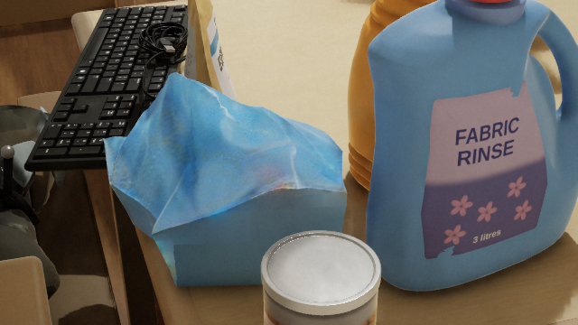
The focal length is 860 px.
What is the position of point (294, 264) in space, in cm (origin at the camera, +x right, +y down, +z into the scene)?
(0.4, 7.7, 64.8)

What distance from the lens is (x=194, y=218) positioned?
2.421 feet

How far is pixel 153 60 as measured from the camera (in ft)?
3.77

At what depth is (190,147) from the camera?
80.8cm

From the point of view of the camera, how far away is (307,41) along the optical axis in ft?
4.12

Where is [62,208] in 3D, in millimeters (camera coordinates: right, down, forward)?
(-277, 56, 1054)

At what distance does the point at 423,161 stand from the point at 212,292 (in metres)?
0.23

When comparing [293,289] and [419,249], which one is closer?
[293,289]

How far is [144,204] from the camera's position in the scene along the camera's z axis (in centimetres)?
80.4

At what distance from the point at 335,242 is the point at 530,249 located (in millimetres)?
233

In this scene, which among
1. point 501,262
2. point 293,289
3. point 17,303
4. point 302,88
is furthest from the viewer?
point 302,88

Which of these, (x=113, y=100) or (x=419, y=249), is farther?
(x=113, y=100)

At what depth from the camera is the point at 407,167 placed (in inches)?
28.32

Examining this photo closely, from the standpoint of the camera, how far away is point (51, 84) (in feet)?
9.41

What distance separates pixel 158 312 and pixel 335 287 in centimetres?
122.8

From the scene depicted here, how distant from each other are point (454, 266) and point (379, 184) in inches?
3.96

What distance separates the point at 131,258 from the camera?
156.2 centimetres
